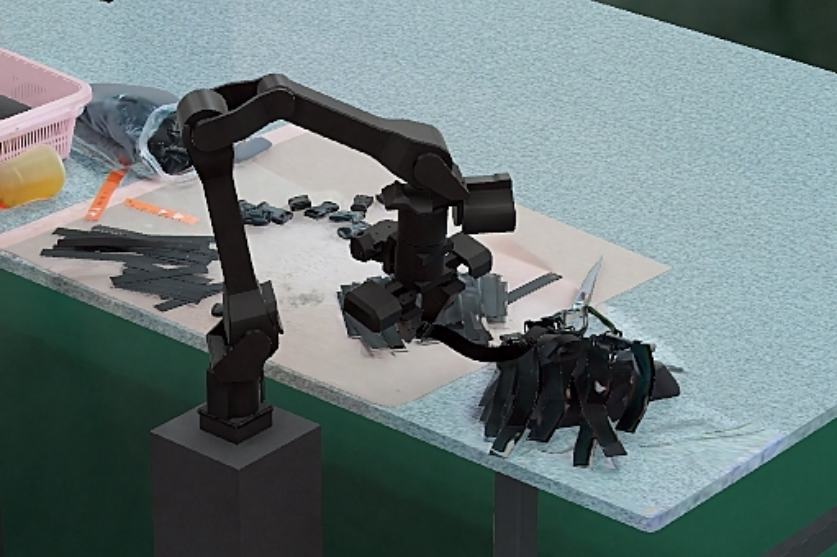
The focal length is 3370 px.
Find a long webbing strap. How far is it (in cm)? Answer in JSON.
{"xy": [156, 258], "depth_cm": 429.4}
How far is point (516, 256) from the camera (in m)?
4.29
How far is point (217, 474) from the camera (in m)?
3.84
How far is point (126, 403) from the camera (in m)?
5.53
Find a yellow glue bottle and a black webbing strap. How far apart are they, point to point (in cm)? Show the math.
Yellow glue bottle: at (13, 182), depth ≈ 440.3 cm
Black webbing strap: at (144, 276), depth ≈ 424.0 cm
Offset in the image plane ≈ 22.0 cm
Depth offset = 440.3 − 424.0 = 16.3 cm
Straight-line distance = √(offset in the image plane² + depth offset²) = √(22.0² + 16.3²) = 27.4 cm
